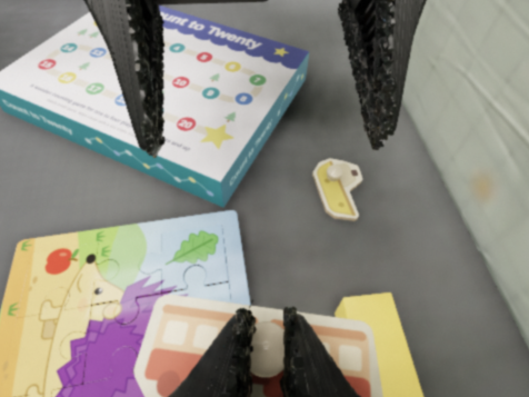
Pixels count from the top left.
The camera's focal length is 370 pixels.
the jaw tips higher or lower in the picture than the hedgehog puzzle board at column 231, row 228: lower
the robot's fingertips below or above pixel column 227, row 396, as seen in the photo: above
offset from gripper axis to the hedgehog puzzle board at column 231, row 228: left: 0.029 m / down: 0.055 m
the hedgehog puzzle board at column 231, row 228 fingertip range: 0.163 m
